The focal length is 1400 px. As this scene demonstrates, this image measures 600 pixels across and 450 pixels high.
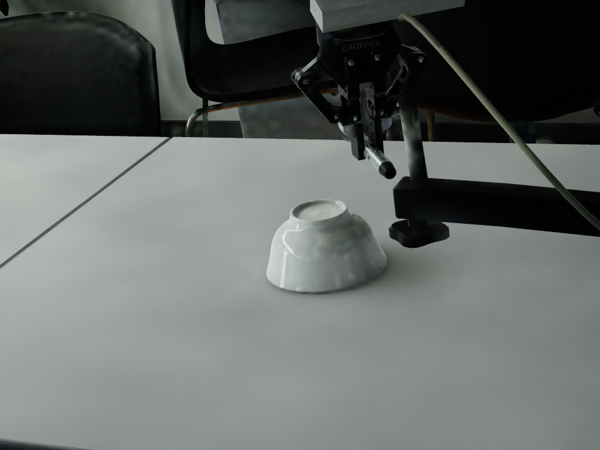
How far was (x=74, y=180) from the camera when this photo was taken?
5.950ft

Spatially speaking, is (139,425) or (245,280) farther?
(245,280)

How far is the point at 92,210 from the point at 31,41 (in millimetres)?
733

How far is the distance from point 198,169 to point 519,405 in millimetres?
741

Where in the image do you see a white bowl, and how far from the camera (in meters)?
(318, 232), 1.414 meters

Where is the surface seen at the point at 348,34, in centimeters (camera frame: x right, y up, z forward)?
(4.4, 17.5, 128.0)

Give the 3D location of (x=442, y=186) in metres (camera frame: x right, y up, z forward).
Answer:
(0.081, 0.022, 0.798)

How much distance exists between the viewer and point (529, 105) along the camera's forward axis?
267.0cm

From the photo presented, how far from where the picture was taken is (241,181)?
1735 mm

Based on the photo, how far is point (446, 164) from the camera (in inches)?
67.07

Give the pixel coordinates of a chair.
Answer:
(228, 66)

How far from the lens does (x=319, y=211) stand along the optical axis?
1447 mm

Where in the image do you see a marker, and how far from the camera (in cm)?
(370, 151), 134.0 cm

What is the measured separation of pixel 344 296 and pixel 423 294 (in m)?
0.079

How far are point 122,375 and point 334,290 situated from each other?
0.789 feet

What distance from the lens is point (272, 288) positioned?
1434mm

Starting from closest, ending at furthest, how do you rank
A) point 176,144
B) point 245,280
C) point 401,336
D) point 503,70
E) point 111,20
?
point 401,336 < point 245,280 < point 176,144 < point 111,20 < point 503,70

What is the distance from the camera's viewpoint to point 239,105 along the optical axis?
2990mm

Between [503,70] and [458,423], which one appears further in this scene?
[503,70]

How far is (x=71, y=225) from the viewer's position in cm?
166.7
